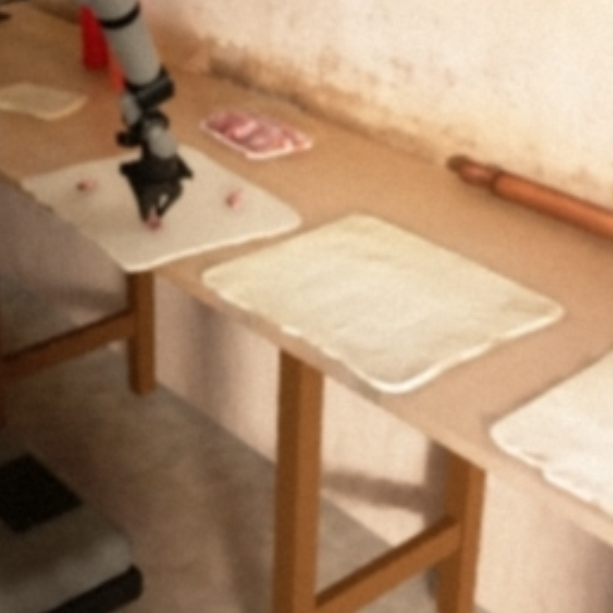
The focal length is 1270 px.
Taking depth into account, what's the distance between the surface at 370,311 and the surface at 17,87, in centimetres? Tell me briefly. About 113 cm apart.
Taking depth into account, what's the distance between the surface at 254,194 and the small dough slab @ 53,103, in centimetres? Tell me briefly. About 58 cm apart.
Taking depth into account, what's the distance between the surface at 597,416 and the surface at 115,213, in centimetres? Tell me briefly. About 84 cm apart.
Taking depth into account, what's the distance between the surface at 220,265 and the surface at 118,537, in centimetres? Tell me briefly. About 73 cm apart.
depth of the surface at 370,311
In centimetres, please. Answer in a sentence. The surface at 370,311 sits about 181 cm away.
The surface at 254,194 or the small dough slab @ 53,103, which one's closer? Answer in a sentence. The surface at 254,194 is closer to the camera.
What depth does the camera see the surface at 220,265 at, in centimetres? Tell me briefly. 191 cm, roughly.
